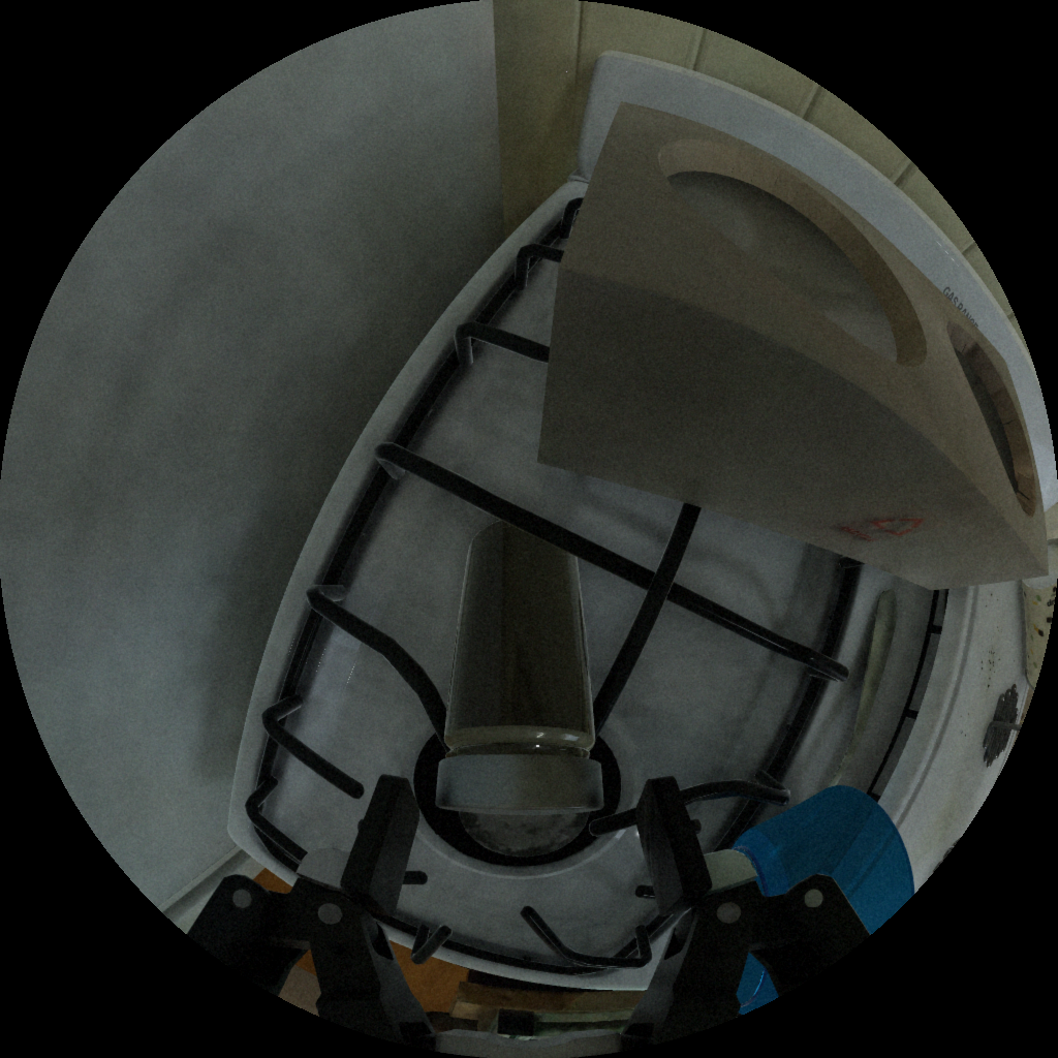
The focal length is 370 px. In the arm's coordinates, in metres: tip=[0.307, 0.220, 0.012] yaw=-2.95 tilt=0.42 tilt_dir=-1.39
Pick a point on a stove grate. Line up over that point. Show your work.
Stove grate: at (667, 568)
Spot straight below the gripper: (527, 762)
Error right in the picture ≈ 0.045 m
Error up in the picture ≈ 0.063 m
Picture right, in the arm's axes = (cos(yaw), sin(yaw)) = (cos(-2.95), sin(-2.95)) = (-0.982, -0.190)
Picture up, in the arm's axes = (-sin(yaw), cos(yaw)) = (0.190, -0.982)
Move = error right × picture right + error up × picture up = 0.045 × (-0.982, -0.190) + 0.063 × (0.190, -0.982) = (-0.032, -0.070) m
Goal = tip + move = (0.307, 0.220) + (-0.032, -0.070) = (0.275, 0.150) m
Length of the move = √((-0.032)² + (-0.070)²) = 0.077 m
Lined up before moving (within 0.02 m)? 0.077 ≥ 0.02, so no
